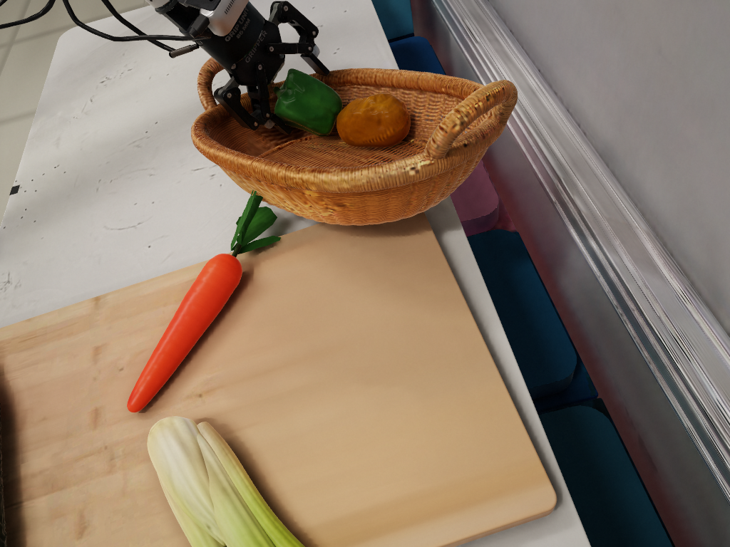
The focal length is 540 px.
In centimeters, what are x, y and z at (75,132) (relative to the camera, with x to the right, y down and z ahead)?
(-45.7, -22.2, 84.8)

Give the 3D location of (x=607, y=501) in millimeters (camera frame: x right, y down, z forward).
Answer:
(270, 254, 597)

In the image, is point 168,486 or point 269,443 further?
point 269,443

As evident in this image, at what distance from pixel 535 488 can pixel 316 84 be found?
1.641 ft

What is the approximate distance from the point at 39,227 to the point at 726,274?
0.816 meters

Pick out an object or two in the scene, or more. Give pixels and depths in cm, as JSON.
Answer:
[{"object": "green bell pepper", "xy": [308, 102], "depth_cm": 65.3}, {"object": "green celery", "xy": [215, 488], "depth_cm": 42.3}]

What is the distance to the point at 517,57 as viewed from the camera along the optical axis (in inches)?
31.98

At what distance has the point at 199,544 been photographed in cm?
41.1

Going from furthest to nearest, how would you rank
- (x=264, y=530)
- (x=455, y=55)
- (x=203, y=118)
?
(x=455, y=55) > (x=203, y=118) > (x=264, y=530)

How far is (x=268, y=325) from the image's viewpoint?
0.545m

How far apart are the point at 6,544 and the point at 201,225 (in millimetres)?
377

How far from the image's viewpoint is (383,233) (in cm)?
58.7

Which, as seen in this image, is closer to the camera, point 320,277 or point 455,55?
point 320,277

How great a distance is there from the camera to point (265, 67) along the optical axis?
646mm

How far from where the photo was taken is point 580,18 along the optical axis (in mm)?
636

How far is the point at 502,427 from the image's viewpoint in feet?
1.454

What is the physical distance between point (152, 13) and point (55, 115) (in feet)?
0.997

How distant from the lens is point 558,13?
0.687m
